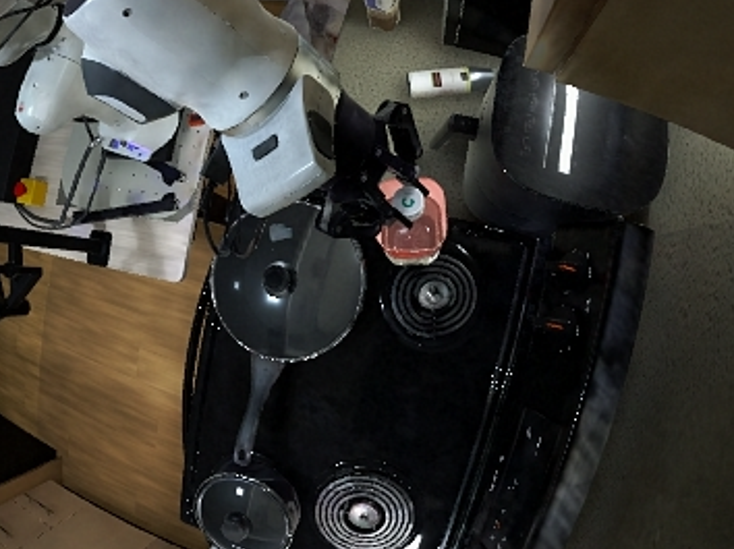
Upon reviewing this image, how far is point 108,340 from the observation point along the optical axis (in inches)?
71.16

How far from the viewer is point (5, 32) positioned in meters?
0.406

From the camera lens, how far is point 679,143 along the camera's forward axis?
0.495 metres

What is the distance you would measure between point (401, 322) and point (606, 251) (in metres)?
0.381

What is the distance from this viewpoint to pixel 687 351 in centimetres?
40.6

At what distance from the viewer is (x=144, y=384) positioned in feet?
5.848

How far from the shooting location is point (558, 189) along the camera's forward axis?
1.673 feet

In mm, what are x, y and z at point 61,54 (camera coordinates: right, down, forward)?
(-499, -355, 529)

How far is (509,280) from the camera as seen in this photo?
749mm

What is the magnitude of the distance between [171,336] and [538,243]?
1589 millimetres

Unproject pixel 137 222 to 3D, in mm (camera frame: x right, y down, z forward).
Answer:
(-553, -125, 956)

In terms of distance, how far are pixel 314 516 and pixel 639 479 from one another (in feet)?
1.977

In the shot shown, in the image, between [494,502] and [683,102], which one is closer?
[683,102]

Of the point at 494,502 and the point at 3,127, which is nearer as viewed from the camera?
the point at 494,502

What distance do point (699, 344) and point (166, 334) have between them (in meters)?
1.875

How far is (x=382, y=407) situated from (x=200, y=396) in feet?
1.170

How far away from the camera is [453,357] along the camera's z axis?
0.756m

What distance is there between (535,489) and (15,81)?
158.6 cm

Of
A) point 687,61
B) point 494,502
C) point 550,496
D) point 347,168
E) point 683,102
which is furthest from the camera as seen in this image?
point 494,502

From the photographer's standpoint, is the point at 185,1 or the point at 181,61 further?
the point at 181,61

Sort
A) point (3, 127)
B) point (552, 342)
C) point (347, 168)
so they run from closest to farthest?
point (347, 168) < point (552, 342) < point (3, 127)

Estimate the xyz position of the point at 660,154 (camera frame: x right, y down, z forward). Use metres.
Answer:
(0.397, -0.164, 0.487)

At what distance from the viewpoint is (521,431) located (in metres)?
0.560
